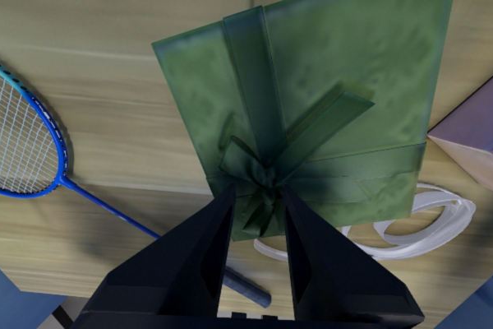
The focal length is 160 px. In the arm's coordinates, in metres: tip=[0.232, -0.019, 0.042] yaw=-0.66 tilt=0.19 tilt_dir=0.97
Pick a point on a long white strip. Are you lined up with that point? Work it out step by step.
Long white strip: pixel (463, 216)
Where the gripper would land: (259, 186)
Error right in the picture ≈ 0.296 m
Error up in the picture ≈ -0.096 m
Picture right, in the arm's axes = (cos(yaw), sin(yaw)) = (cos(-0.66), sin(-0.66)) = (0.790, -0.613)
Picture up, in the arm's axes = (-sin(yaw), cos(yaw)) = (0.613, 0.790)
Move = error right * picture right + error up * picture up = 0.296 * (0.790, -0.613) + (-0.096) * (0.613, 0.790) = (0.175, -0.257) m
Target = tip + move = (0.232, -0.019) + (0.175, -0.257) = (0.407, -0.276) m
Length of the move = sqrt(0.175^2 + (-0.257)^2) = 0.311 m
Lined up (within 0.02 m)? 0.311 >= 0.02, so no
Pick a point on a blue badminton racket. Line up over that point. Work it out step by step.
Blue badminton racket: pixel (52, 129)
Where the gripper would land: (259, 186)
Error right in the picture ≈ -0.261 m
Error up in the picture ≈ 0.019 m
Picture right, in the arm's axes = (cos(yaw), sin(yaw)) = (cos(-0.66), sin(-0.66)) = (0.790, -0.613)
Picture up, in the arm's axes = (-sin(yaw), cos(yaw)) = (0.613, 0.790)
Move = error right * picture right + error up * picture up = -0.261 * (0.790, -0.613) + 0.019 * (0.613, 0.790) = (-0.195, 0.175) m
Target = tip + move = (0.232, -0.019) + (-0.195, 0.175) = (0.037, 0.156) m
Length of the move = sqrt((-0.195)^2 + 0.175^2) = 0.262 m
Lined up to begin with (within 0.02 m)? 0.262 >= 0.02, so no
